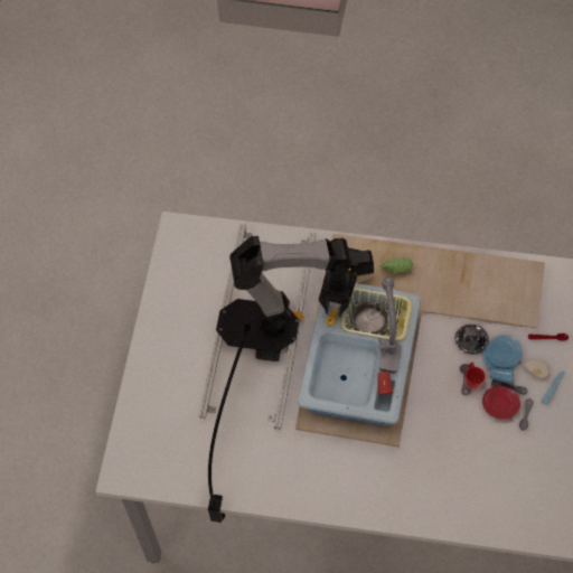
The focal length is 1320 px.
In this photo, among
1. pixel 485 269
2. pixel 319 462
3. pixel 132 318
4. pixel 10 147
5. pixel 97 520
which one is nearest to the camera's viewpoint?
pixel 319 462

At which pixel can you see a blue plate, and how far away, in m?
(498,346), 3.745 m

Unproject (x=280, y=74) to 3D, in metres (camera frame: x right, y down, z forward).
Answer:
(-0.024, -0.829, 5.181)

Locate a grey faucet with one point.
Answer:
[388, 363]

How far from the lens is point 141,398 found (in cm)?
371.3

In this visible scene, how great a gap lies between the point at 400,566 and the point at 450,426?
0.764 m

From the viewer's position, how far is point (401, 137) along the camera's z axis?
5.016 metres

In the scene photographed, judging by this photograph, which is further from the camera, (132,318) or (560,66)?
(560,66)

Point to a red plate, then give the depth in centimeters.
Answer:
(500, 409), 365.3 centimeters

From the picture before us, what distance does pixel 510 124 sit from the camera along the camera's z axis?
5.026 metres

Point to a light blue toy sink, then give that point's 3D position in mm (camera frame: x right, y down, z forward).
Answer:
(350,374), at (179, 245, 3688)

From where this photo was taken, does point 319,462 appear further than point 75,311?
No

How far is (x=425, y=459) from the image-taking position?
359.6 centimetres

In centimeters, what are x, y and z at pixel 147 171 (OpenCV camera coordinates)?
(-52.4, -43.1, 497.8)

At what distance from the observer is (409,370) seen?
371.4cm

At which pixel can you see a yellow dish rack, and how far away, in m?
[401,331], 3.722 m

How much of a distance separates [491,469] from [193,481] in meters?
0.808

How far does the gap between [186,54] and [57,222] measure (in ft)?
2.929

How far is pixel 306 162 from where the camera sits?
4.973 meters

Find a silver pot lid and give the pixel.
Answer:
(472, 340)

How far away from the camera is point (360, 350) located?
3.718 m

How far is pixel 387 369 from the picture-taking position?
360.4cm

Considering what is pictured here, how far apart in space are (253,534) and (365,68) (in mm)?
1928
